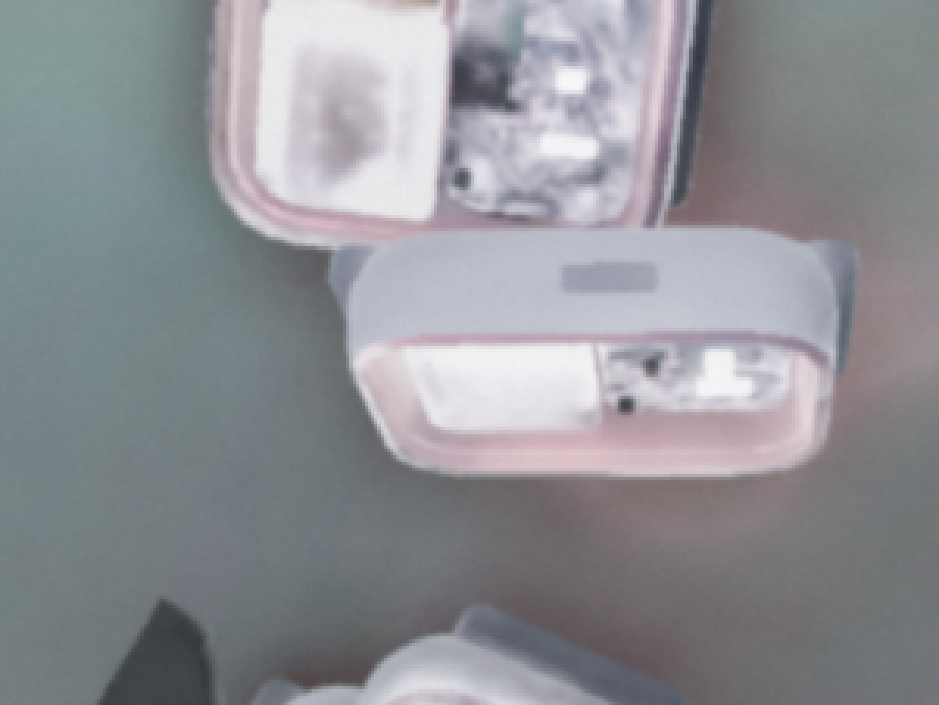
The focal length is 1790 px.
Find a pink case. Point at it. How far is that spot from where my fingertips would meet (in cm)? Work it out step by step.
Where the fingertips would meet: pixel (666, 658), depth: about 13.8 cm
Pink case: pixel (694, 372), depth: about 17.8 cm
Forward = object depth - fingertip depth = 17.8 - 13.8 = 4.0 cm
Right of the fingertips: about 0.3 cm
Down from the fingertips: about -1.7 cm
Straight-line distance = sqrt(forward^2 + right^2 + down^2) = sqrt(4.0^2 + 0.3^2 + (-1.7)^2) = 4.4 cm
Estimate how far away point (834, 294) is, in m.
0.164
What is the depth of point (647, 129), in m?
0.176
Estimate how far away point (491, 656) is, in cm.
18.2
